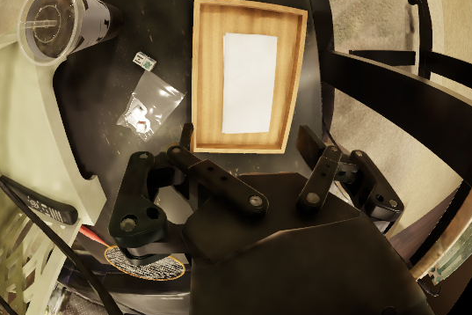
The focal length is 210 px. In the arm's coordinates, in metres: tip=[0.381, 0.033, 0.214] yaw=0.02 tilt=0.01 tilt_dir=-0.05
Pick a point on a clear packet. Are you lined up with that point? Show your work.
Clear packet: pixel (147, 107)
Going straight down, the gripper lands at: (227, 81)
Error right in the image ≈ -0.131 m
Error up in the image ≈ -0.042 m
Image right, in the arm's axes = (cos(yaw), sin(yaw)) = (cos(0.02), sin(0.02)) = (1.000, 0.020)
Image up, in the arm's axes = (-sin(yaw), cos(yaw)) = (-0.020, 1.000)
Move = error right · image right + error up · image up = -0.131 · (1.000, 0.020) + (-0.042) · (-0.020, 1.000) = (-0.130, -0.045) m
Goal = tip + move = (0.381, 0.033) + (-0.130, -0.045) = (0.251, -0.012) m
Distance to move = √((-0.130)² + (-0.045)²) = 0.138 m
Lined up (within 0.02 m)? 0.138 ≥ 0.02, so no
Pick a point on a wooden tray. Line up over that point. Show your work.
Wooden tray: pixel (206, 65)
Going straight down, the gripper lands at: (227, 81)
Error right in the image ≈ -0.033 m
Error up in the image ≈ 0.025 m
Image right, in the arm's axes = (cos(yaw), sin(yaw)) = (cos(0.02), sin(0.02)) = (1.000, 0.020)
Image up, in the arm's axes = (-sin(yaw), cos(yaw)) = (-0.020, 1.000)
Move = error right · image right + error up · image up = -0.033 · (1.000, 0.020) + 0.025 · (-0.020, 1.000) = (-0.034, 0.024) m
Goal = tip + move = (0.381, 0.033) + (-0.034, 0.024) = (0.347, 0.057) m
Distance to move = √((-0.034)² + 0.024²) = 0.042 m
Lined up before moving (within 0.02 m)? 0.042 ≥ 0.02, so no
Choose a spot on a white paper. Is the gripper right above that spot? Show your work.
White paper: pixel (254, 73)
Going straight down, the gripper lands at: (227, 81)
Error right in the image ≈ 0.042 m
Error up in the image ≈ 0.015 m
Image right, in the arm's axes = (cos(yaw), sin(yaw)) = (cos(0.02), sin(0.02)) = (1.000, 0.020)
Image up, in the arm's axes = (-sin(yaw), cos(yaw)) = (-0.020, 1.000)
Move = error right · image right + error up · image up = 0.042 · (1.000, 0.020) + 0.015 · (-0.020, 1.000) = (0.042, 0.016) m
Goal = tip + move = (0.381, 0.033) + (0.042, 0.016) = (0.423, 0.049) m
Distance to move = √(0.042² + 0.016²) = 0.045 m
Lined up (within 0.02 m)? 0.045 ≥ 0.02, so no
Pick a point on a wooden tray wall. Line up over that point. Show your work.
Wooden tray wall: pixel (260, 147)
Going straight down, the gripper lands at: (227, 81)
Error right in the image ≈ 0.066 m
Error up in the image ≈ -0.116 m
Image right, in the arm's axes = (cos(yaw), sin(yaw)) = (cos(0.02), sin(0.02)) = (1.000, 0.020)
Image up, in the arm's axes = (-sin(yaw), cos(yaw)) = (-0.020, 1.000)
Move = error right · image right + error up · image up = 0.066 · (1.000, 0.020) + (-0.116) · (-0.020, 1.000) = (0.068, -0.115) m
Goal = tip + move = (0.381, 0.033) + (0.068, -0.115) = (0.449, -0.082) m
Distance to move = √(0.068² + (-0.115)²) = 0.134 m
Lined up before moving (within 0.02 m)? 0.134 ≥ 0.02, so no
